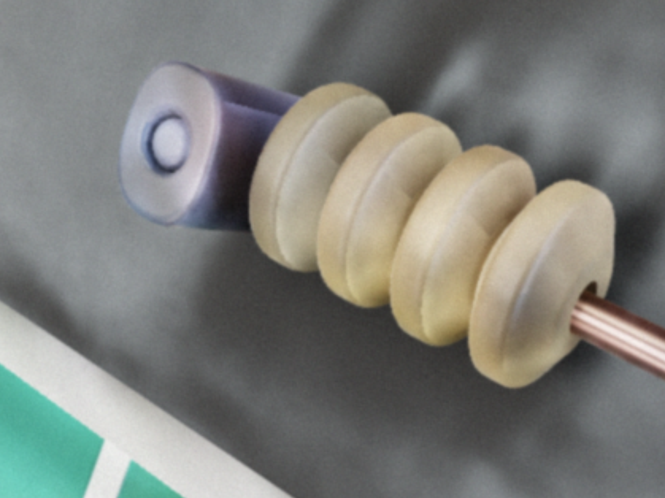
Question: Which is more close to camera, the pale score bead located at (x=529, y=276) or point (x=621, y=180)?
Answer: the pale score bead located at (x=529, y=276)

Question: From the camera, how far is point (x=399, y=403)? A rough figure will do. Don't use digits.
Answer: seven inches

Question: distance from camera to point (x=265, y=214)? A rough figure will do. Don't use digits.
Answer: six inches

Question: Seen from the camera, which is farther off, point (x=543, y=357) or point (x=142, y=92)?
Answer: point (x=142, y=92)

